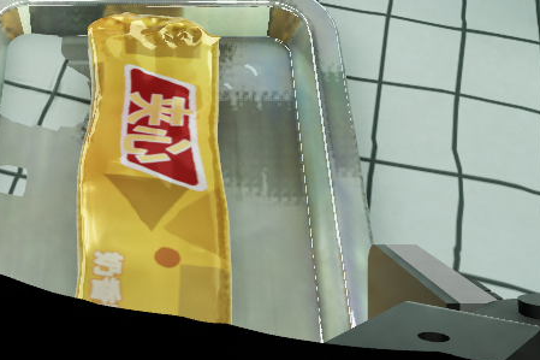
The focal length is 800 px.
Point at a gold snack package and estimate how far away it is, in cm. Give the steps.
Location: (136, 108)
Opposite edges: (78, 166), (221, 169)
Size in pixels = sqrt((221 - 78)^2 + (169 - 166)^2) = 143 px
Physical size ≈ 5.3 cm
Distance = focal length * physical size / size in pixels = 800 * 5.3 / 143 = 29.7 cm
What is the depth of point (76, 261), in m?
0.318
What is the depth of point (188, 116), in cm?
31.3
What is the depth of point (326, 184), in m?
0.326
